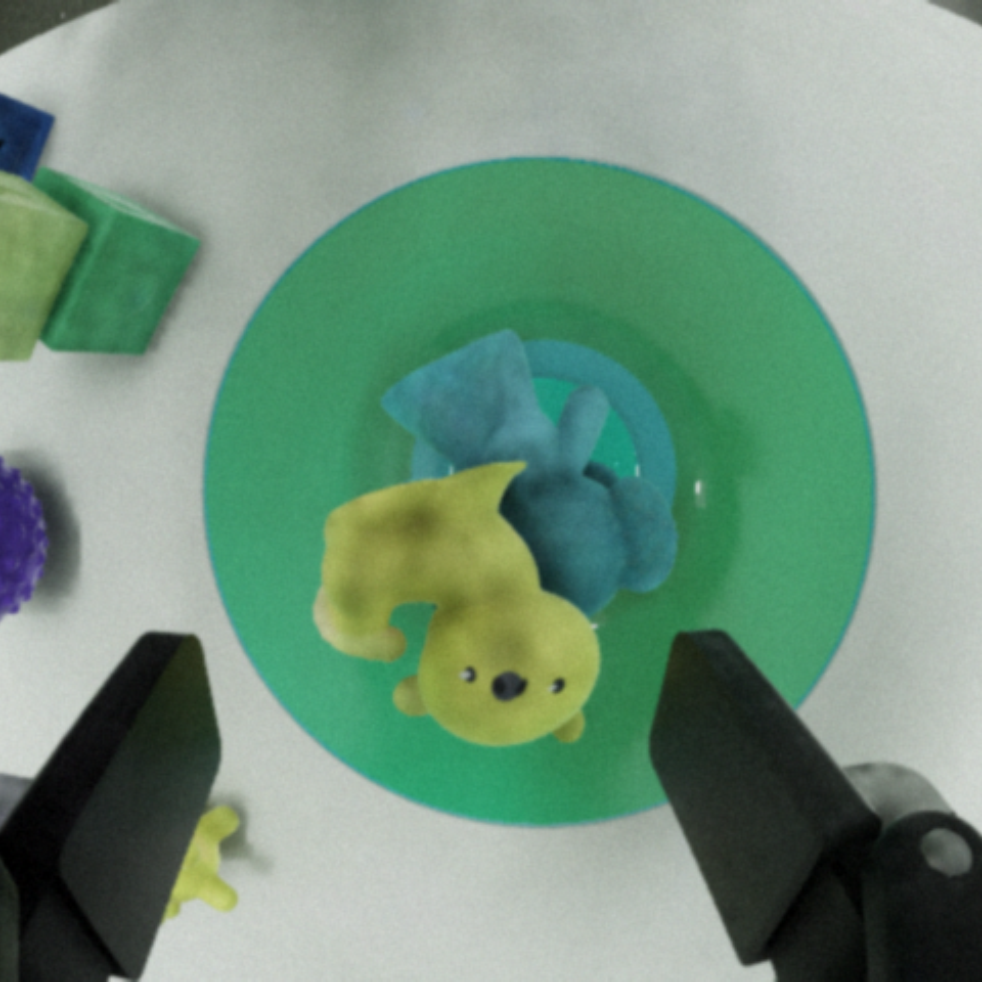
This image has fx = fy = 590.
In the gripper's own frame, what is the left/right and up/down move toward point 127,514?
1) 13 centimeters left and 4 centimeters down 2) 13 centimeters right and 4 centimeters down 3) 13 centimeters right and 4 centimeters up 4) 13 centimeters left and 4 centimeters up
1) 13 centimeters left and 4 centimeters down
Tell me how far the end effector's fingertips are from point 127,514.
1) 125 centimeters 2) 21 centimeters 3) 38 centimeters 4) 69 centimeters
2) 21 centimeters
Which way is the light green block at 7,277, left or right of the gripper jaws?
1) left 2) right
1) left
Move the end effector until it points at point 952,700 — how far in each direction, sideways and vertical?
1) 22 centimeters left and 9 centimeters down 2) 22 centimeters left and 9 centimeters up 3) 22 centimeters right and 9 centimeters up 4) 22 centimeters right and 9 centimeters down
4) 22 centimeters right and 9 centimeters down
